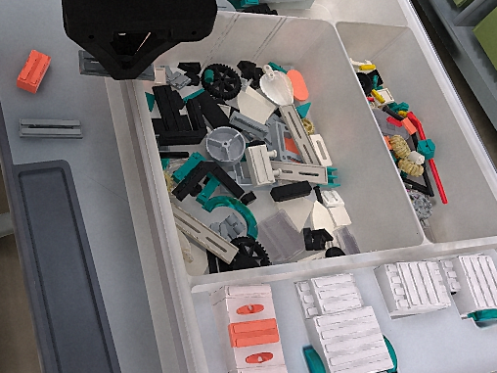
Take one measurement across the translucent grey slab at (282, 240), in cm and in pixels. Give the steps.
Real size ~ 3.6 cm
Opposite edges: (267, 217), (294, 257)
Apparent size = sqrt((294 - 267)**2 + (257 - 217)**2) = 48 px
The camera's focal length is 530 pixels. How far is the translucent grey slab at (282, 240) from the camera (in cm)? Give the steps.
Depth = focal length * real size / apparent size = 530 * 3.6 / 48 = 39.8 cm
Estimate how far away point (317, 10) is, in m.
0.584
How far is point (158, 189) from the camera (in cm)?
32.8
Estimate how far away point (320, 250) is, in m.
0.426
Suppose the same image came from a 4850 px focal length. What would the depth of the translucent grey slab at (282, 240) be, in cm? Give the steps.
Depth = focal length * real size / apparent size = 4850 * 3.6 / 48 = 363.8 cm
